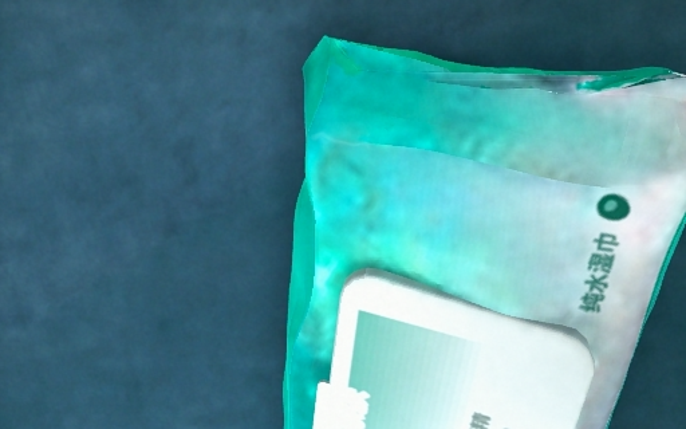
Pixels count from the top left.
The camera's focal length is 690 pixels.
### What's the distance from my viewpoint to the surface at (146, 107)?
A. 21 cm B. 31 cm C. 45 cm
A. 21 cm

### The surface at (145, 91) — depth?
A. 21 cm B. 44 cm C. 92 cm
A. 21 cm

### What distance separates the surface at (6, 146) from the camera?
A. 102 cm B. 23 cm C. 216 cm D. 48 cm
B. 23 cm

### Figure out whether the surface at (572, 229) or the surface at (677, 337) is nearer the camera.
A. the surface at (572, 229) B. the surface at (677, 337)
A. the surface at (572, 229)

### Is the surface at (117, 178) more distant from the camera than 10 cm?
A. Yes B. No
A. Yes

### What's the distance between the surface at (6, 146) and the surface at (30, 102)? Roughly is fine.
2 cm

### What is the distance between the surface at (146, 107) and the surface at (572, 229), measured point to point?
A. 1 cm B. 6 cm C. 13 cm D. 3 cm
C. 13 cm

